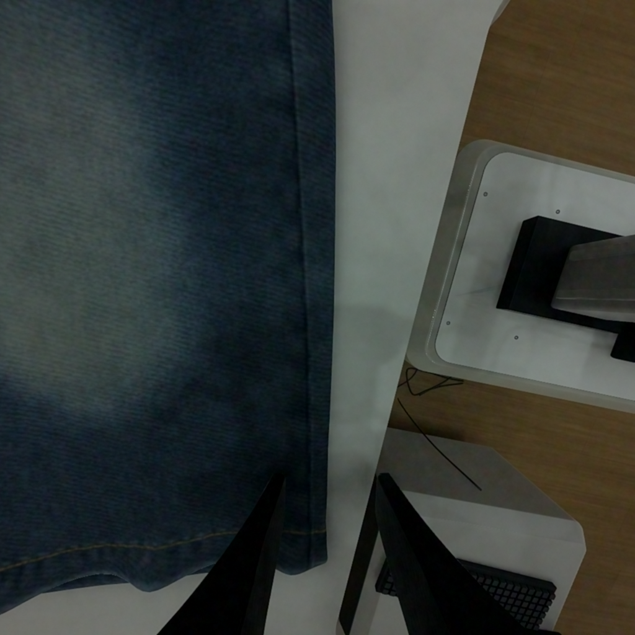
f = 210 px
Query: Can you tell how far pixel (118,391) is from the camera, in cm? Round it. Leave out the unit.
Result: 9
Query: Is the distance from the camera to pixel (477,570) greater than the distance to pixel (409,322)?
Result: Yes.
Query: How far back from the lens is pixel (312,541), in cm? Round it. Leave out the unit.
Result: 10
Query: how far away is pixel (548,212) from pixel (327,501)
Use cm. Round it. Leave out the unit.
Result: 62
